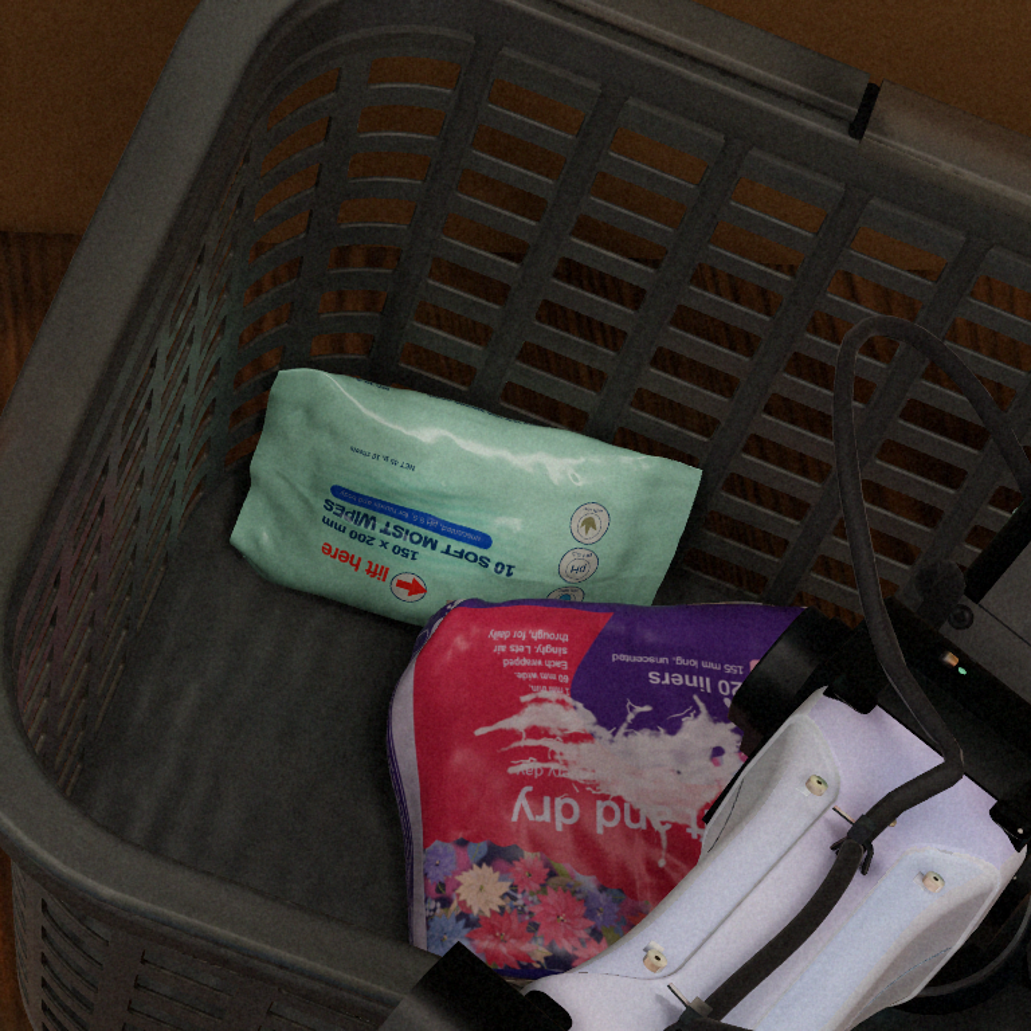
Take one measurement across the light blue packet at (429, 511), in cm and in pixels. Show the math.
Physical size ≈ 13.0 cm
Edge pixels: (251, 464), (665, 573)
Apparent size = √((665 − 251)² + (573 − 464)²) = 428 px
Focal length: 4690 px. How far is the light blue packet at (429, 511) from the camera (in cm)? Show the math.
Depth = focal length × physical size ÷ apparent size = 4690 × 13.0 ÷ 428 = 142.5 cm
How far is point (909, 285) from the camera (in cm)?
130.7
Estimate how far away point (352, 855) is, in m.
1.41
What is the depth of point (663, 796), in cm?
138.0
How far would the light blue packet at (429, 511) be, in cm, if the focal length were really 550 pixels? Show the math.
Depth = focal length × physical size ÷ apparent size = 550 × 13.0 ÷ 428 = 16.7 cm
